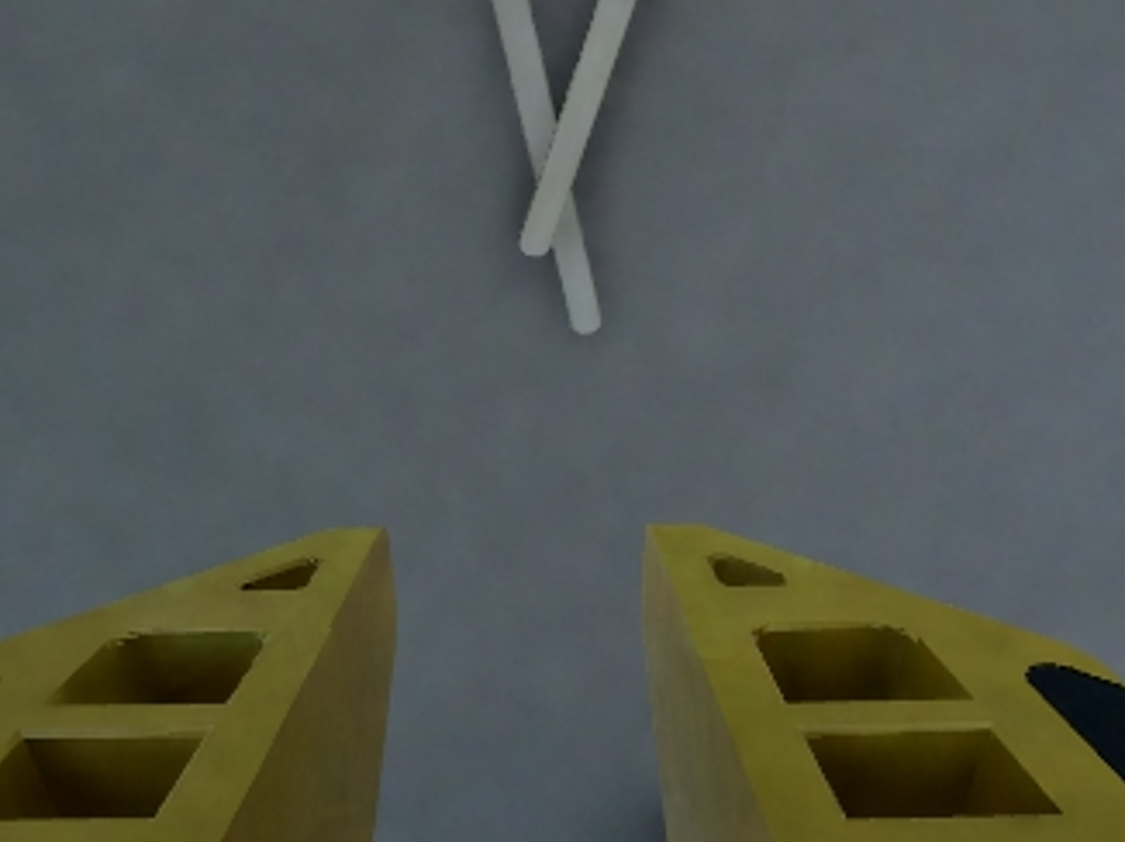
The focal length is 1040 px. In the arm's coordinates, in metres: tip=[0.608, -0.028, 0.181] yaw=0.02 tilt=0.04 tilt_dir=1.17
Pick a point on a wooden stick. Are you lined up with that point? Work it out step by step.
Wooden stick: at (605, 22)
Spot straight below the gripper: (510, 129)
Gap right in the picture ≈ 0.017 m
Gap up in the picture ≈ 0.021 m
Picture right, in the arm's axes = (cos(yaw), sin(yaw)) = (cos(0.02), sin(0.02)) = (1.000, 0.020)
Picture up, in the arm's axes = (-sin(yaw), cos(yaw)) = (-0.020, 1.000)
Move = gap right · picture right + gap up · picture up = 0.017 · (1.000, 0.020) + 0.021 · (-0.020, 1.000) = (0.017, 0.021) m
Goal = tip + move = (0.608, -0.028) + (0.017, 0.021) = (0.625, -0.007) m
Distance to move = √(0.017² + 0.021²) = 0.027 m
Lined up (within 0.02 m)? 0.027 ≥ 0.02, so no
